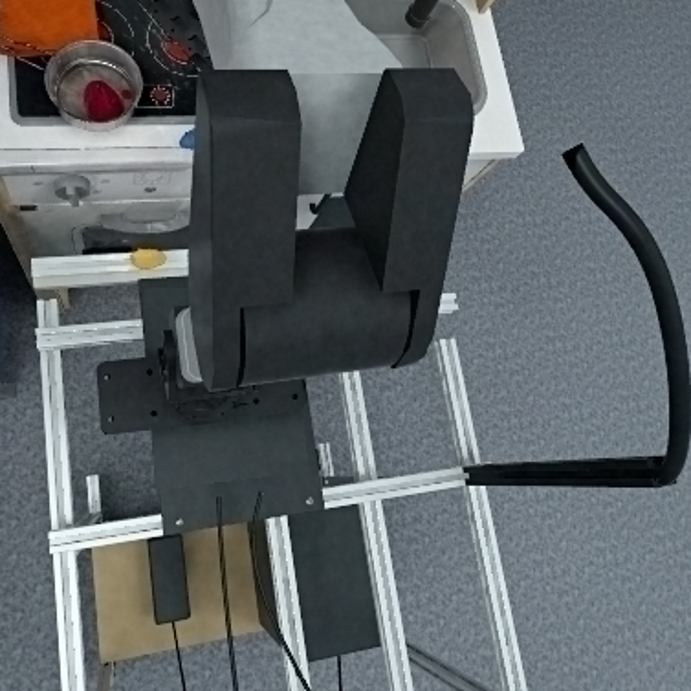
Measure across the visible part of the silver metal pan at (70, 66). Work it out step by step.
Actual size ≈ 8.1 cm
Edge pixels: (47, 90), (100, 40)
Size in pixels = √((100 − 47)² + (90 − 40)²) = 73 px
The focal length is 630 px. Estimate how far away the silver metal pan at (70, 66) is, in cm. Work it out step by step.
Depth = focal length × actual size ÷ size in pixels = 630 × 8.1 ÷ 73 = 69.9 cm
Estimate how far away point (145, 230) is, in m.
0.826
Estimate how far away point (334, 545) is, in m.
0.922
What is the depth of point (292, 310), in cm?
23.2
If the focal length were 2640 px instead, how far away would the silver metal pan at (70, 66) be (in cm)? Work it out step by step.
Depth = focal length × actual size ÷ size in pixels = 2640 × 8.1 ÷ 73 = 292.9 cm
